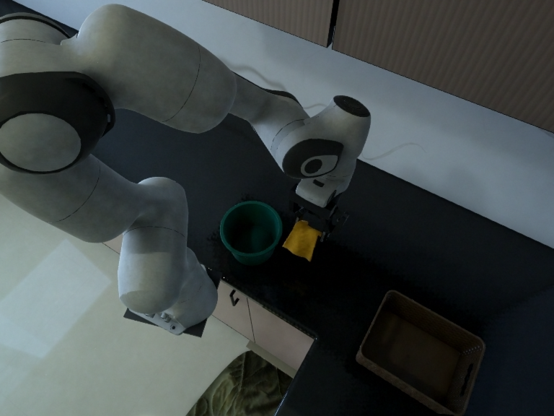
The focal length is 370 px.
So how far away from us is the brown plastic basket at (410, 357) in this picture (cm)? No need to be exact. 90
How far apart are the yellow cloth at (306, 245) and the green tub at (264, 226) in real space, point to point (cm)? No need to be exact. 23
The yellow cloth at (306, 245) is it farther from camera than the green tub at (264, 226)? No.
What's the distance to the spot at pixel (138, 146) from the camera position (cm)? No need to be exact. 124
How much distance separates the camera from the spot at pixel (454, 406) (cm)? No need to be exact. 80
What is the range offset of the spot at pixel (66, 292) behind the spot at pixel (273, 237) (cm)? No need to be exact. 80
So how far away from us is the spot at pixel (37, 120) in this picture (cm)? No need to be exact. 33
